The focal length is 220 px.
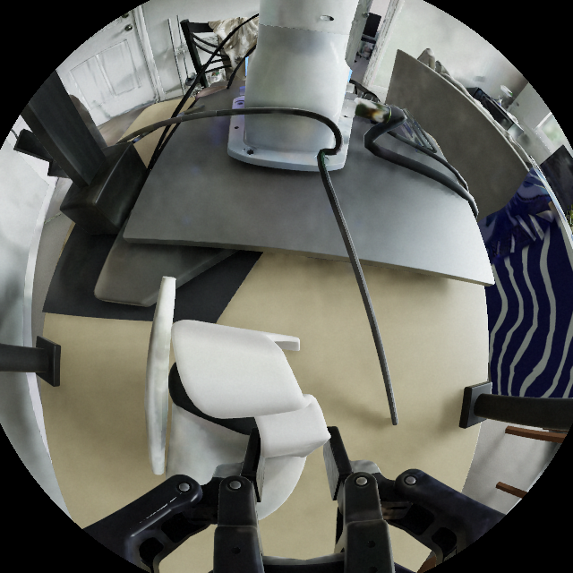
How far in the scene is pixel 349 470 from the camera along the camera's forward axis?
0.206 ft

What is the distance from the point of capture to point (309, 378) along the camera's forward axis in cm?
20.1

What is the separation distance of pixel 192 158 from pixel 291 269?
185mm

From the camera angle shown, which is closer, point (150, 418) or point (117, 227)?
point (150, 418)

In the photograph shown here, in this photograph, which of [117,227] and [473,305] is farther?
[473,305]

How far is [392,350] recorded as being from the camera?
0.214m

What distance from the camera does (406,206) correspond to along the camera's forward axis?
22.6 centimetres

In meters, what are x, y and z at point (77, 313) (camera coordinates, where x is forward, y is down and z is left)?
(0.190, 0.035, 0.271)

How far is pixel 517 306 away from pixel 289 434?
1.084 metres

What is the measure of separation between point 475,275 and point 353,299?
0.181m

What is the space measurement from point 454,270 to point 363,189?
0.148 metres

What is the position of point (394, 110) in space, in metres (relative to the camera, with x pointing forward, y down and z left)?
(0.184, -0.216, -0.133)

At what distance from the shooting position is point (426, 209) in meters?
0.229

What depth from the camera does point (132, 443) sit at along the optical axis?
0.160 m

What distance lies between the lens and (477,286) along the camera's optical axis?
24.8 cm

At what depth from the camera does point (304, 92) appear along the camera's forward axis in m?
0.156
